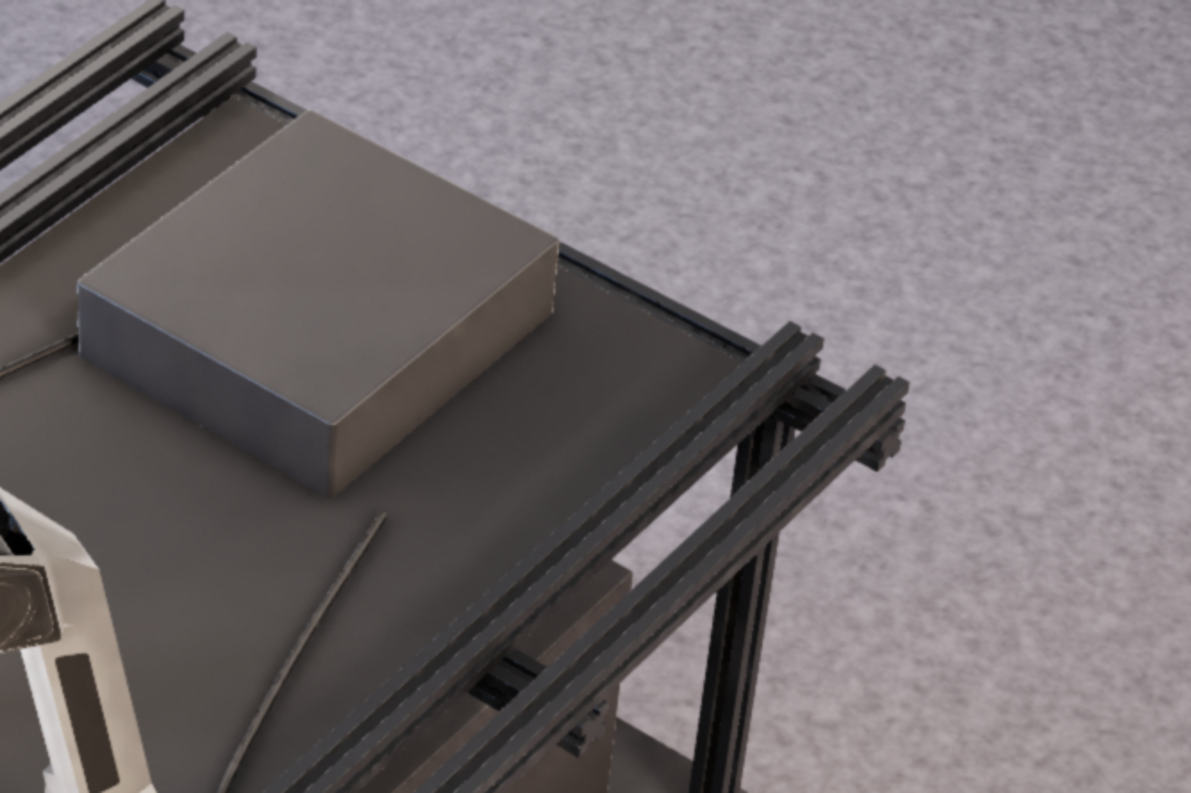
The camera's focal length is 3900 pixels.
* **the wires at 22,363 to the box at 386,299 straight line (meters):** 0.3
* **camera-to-wires at 22,363 distance (meters):** 2.7
